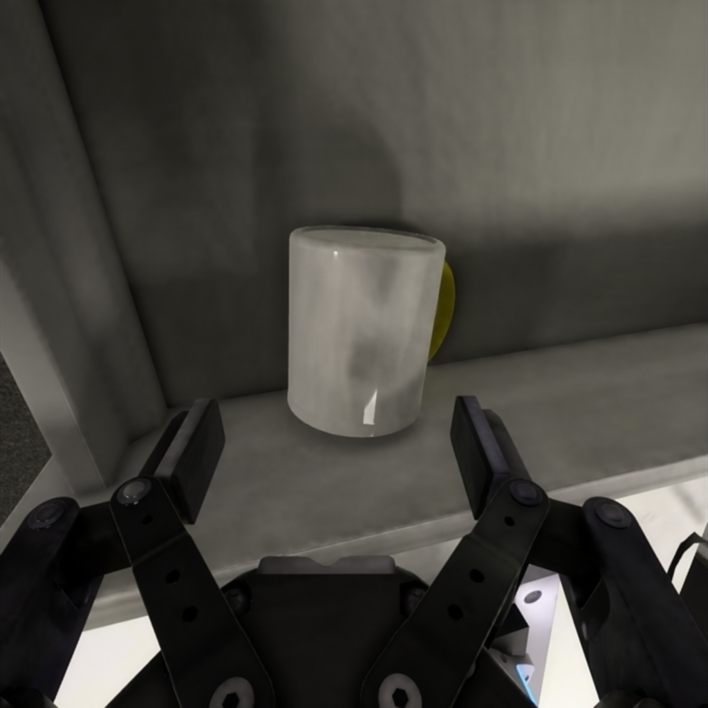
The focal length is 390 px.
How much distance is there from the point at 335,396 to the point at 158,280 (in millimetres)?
127

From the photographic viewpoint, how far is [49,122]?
16.8 centimetres

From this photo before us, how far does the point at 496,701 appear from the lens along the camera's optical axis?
0.214 feet

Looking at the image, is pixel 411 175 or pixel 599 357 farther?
pixel 599 357

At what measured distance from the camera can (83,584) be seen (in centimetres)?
9.8

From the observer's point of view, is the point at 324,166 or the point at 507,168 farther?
the point at 507,168

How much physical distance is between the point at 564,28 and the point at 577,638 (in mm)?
553

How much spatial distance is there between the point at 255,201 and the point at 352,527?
179mm

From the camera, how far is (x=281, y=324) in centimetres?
25.5

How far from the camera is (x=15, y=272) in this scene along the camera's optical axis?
0.150 meters

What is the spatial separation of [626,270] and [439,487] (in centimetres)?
24.1

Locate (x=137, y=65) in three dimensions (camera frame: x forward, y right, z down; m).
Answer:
(0.185, -0.103, -0.138)

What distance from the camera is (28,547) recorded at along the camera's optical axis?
8.7 centimetres

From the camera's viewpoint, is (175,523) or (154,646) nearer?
(175,523)

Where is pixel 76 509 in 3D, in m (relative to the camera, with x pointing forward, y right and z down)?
(0.095, -0.068, 0.038)

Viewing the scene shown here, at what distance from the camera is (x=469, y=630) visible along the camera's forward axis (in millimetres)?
69

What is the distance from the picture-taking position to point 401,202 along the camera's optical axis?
239 millimetres
